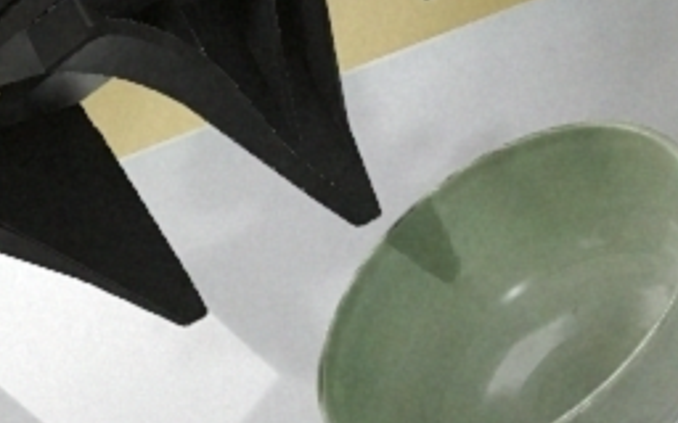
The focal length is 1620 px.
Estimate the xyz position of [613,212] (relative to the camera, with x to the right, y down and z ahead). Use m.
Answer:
(0.088, 0.000, 0.521)

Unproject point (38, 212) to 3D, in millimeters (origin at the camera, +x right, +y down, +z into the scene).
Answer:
(-90, 0, 483)

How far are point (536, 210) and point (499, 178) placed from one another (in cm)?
1.7

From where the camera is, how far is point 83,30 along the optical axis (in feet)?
1.250

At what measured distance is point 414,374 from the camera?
20.80 inches

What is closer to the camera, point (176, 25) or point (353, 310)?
point (176, 25)

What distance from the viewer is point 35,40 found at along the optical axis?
0.389 m

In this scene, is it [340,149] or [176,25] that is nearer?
[176,25]

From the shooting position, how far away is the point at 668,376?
43.1 cm

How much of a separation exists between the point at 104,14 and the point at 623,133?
0.175 metres

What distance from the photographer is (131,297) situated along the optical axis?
496 mm

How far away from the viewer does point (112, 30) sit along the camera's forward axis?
38.3 cm

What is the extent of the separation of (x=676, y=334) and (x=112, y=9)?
168 millimetres

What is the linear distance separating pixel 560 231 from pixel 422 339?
0.188ft

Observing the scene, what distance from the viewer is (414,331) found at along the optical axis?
21.01 inches

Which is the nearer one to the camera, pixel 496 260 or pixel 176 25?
pixel 176 25

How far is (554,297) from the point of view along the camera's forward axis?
0.533 meters
